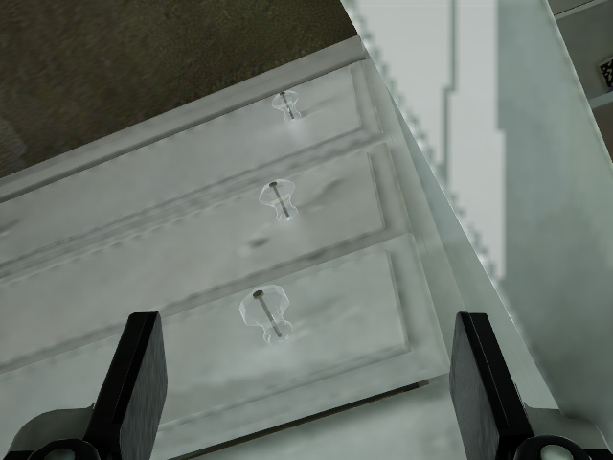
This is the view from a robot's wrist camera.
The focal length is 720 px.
hey which is further back, the drawer at (x=56, y=208) or the point at (x=293, y=158)
Answer in JSON.
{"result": "drawer at (x=56, y=208)"}

What's the distance to the point at (x=171, y=4) from the camera position, in m? Answer in JSON.
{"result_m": 1.034}

From the point at (x=568, y=94), how far is the drawer at (x=56, y=208), in m? Answer in JSON.
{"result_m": 0.905}

Which is the far one, the point at (x=2, y=80) or the point at (x=398, y=354)? Answer in JSON.
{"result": "point at (x=2, y=80)"}

What's the length of the vector from the point at (x=521, y=412) to the point at (x=293, y=158), in m? Answer in JSON.
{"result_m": 0.654}

If you measured from the camera, would the point at (x=521, y=412) or the point at (x=556, y=117) be closer? Answer in JSON.
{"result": "point at (x=556, y=117)"}

